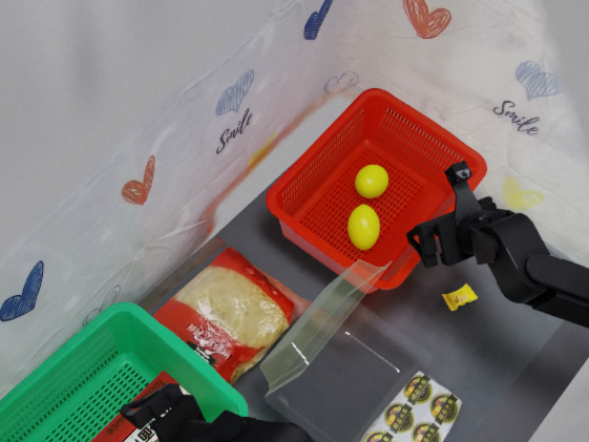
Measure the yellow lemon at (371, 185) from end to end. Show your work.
Actual size ≈ 5.8 cm
Endpoints: (371, 165), (371, 198)
Apparent size = 198 − 165 = 33 px
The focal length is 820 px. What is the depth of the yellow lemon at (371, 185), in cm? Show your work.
Distance from the camera = focal length × actual size ÷ apparent size = 820 × 5.8 ÷ 33 = 144.1 cm
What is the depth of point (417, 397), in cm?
129.2
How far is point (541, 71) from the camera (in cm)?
122.0
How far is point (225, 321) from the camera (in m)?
1.257
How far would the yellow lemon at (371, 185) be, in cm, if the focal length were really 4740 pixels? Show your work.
Distance from the camera = focal length × actual size ÷ apparent size = 4740 × 5.8 ÷ 33 = 833.1 cm
